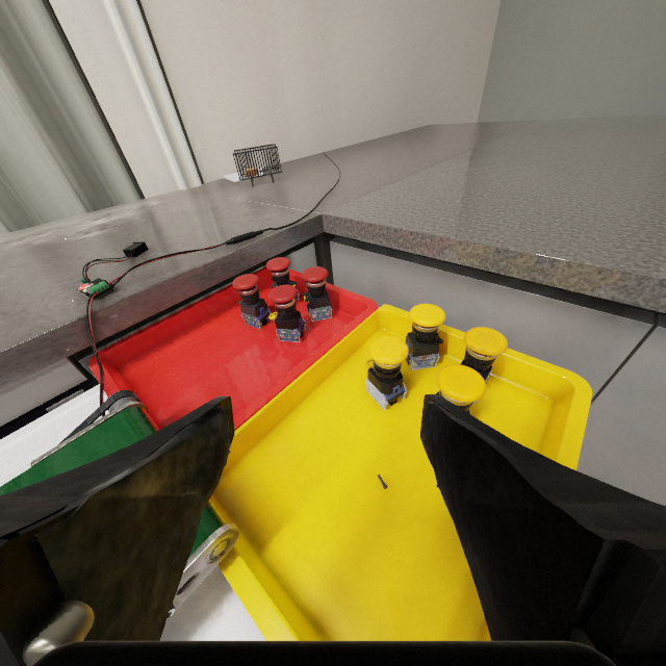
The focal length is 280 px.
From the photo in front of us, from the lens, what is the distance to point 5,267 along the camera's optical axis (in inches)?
18.08

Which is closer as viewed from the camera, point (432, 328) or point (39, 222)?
point (432, 328)

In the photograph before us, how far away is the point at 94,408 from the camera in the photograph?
1.096ft

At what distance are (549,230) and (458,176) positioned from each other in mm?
358

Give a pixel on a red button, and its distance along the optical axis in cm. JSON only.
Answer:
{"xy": [317, 291], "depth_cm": 39.2}

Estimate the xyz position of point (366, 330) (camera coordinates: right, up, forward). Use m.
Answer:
(0.045, 0.004, 0.372)

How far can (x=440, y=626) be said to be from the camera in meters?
0.172

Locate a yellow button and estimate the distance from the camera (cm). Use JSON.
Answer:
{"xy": [382, 392], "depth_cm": 28.3}

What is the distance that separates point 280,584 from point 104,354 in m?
0.346

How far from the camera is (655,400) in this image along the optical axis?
34.9 centimetres

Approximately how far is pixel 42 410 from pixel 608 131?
162.3 cm

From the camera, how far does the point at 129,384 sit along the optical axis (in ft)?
1.159

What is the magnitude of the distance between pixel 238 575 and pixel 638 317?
47.5 cm

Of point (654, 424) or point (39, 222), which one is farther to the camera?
point (39, 222)

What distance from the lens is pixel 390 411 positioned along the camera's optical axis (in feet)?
0.958

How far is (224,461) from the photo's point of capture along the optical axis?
96 millimetres

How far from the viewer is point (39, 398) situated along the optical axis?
1.083 ft

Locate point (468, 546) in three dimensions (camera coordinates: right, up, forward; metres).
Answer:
(0.035, -0.055, 0.071)

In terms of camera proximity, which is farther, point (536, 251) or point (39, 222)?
point (39, 222)
